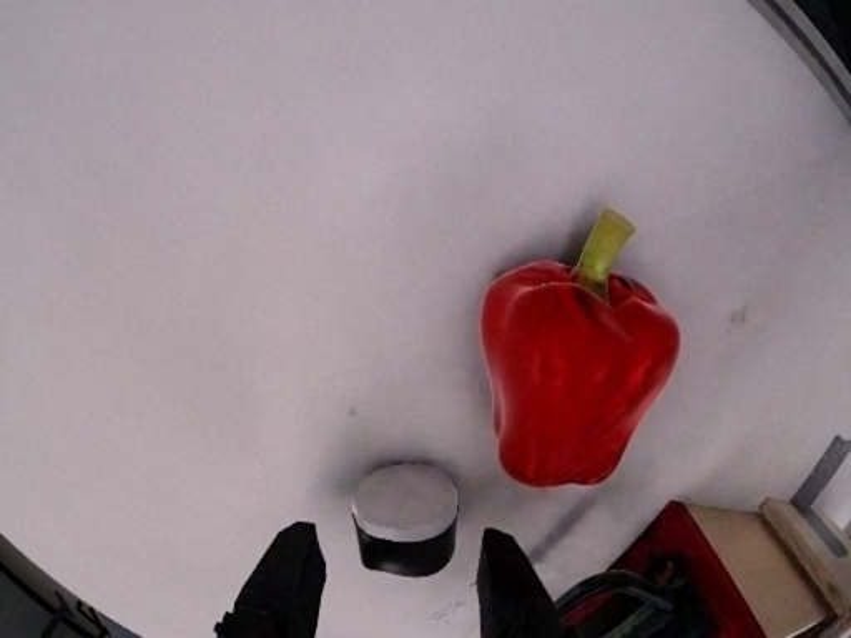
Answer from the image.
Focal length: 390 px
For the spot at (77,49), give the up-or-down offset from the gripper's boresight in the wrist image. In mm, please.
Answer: Up: 182mm.
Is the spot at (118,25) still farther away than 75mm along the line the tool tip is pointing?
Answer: No.
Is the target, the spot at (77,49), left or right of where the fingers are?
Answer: Left.
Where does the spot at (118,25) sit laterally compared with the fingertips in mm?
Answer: Left: 104mm.
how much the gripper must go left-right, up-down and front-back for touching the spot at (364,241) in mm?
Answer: Left: 10mm, then up: 93mm, then forward: 32mm.
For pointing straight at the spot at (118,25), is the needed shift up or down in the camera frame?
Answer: Up.
